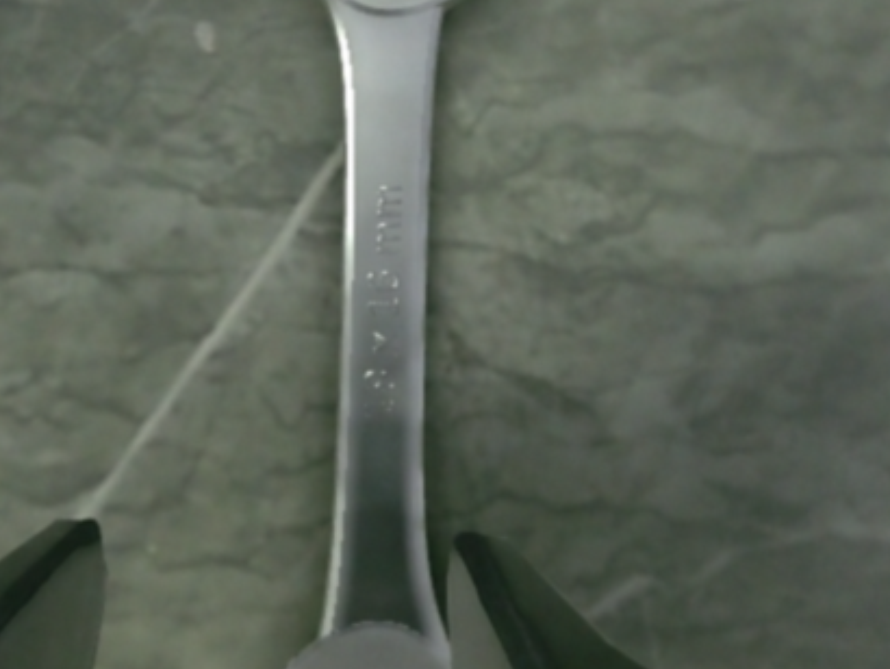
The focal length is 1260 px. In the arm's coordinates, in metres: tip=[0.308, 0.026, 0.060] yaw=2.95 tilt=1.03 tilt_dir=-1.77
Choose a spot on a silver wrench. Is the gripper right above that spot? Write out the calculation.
Silver wrench: at (398, 617)
Going straight down, the gripper lands at: (300, 538)
Offset right in the image: about 0.017 m
Offset up in the image: about -0.013 m
Image right, in the arm's axes = (cos(yaw), sin(yaw)) = (cos(2.95), sin(2.95)) = (-0.982, 0.190)
Image up, in the arm's axes = (-sin(yaw), cos(yaw)) = (-0.190, -0.982)
Move = offset right * image right + offset up * image up = 0.017 * (-0.982, 0.190) + (-0.013) * (-0.190, -0.982) = (-0.014, 0.016) m
Target = tip + move = (0.308, 0.026) + (-0.014, 0.016) = (0.294, 0.042) m
Distance to move = sqrt((-0.014)^2 + 0.016^2) = 0.021 m
Lined up (within 0.02 m)? 0.021 >= 0.02, so no
